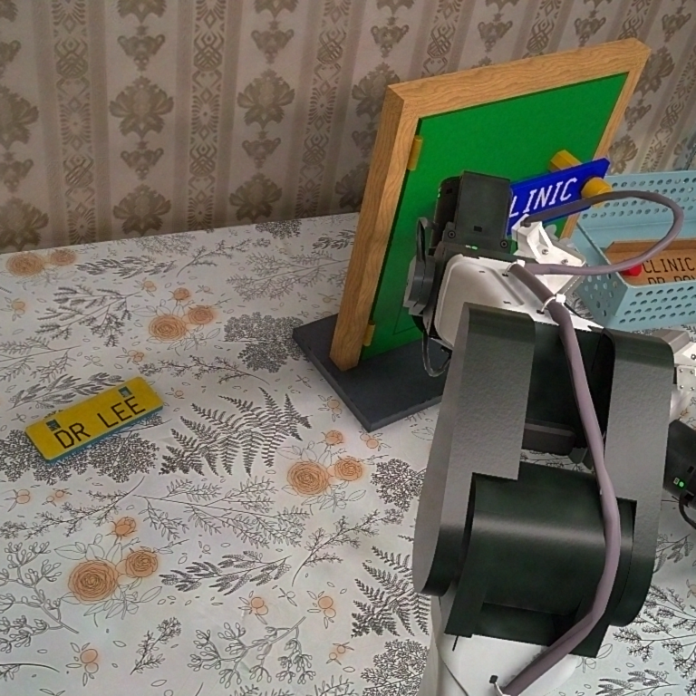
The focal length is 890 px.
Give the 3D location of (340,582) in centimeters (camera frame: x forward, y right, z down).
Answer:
(77.3, -0.7, 20.3)

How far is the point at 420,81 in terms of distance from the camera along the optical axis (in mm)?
731

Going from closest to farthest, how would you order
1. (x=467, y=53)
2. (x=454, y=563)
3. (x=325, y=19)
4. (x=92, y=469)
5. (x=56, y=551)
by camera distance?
(x=454, y=563) → (x=56, y=551) → (x=92, y=469) → (x=325, y=19) → (x=467, y=53)

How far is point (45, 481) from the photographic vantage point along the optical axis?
2.608ft

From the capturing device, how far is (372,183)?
0.777m

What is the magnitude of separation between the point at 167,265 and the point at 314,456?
310 millimetres

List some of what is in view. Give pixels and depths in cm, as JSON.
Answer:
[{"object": "lee plate", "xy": [80, 434], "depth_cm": 82.8}]

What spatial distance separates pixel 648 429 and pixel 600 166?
54.5 cm

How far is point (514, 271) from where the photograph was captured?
19.54 inches

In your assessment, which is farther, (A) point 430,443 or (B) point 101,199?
(B) point 101,199

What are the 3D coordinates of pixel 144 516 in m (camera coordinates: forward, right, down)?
(0.787, -0.180, 0.149)

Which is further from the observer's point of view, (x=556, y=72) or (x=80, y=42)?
(x=80, y=42)

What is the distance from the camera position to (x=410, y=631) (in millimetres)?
751

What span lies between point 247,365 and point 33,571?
302 mm

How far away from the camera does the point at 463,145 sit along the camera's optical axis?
786 mm

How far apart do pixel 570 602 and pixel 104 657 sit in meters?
0.453

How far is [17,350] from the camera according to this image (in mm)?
897

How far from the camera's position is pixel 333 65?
1.014m
